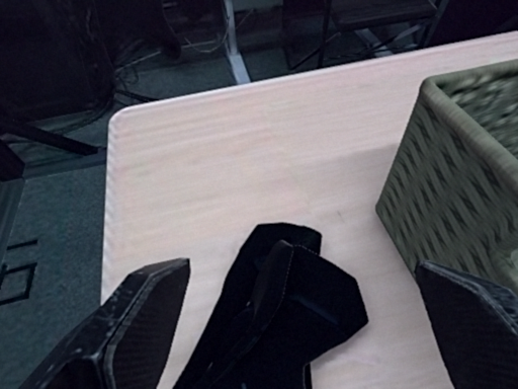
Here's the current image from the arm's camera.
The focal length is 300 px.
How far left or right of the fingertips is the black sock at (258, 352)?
0.7 inches left
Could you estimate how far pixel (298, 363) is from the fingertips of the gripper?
4.0 inches
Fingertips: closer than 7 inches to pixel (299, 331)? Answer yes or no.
yes
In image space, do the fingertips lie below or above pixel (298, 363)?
above
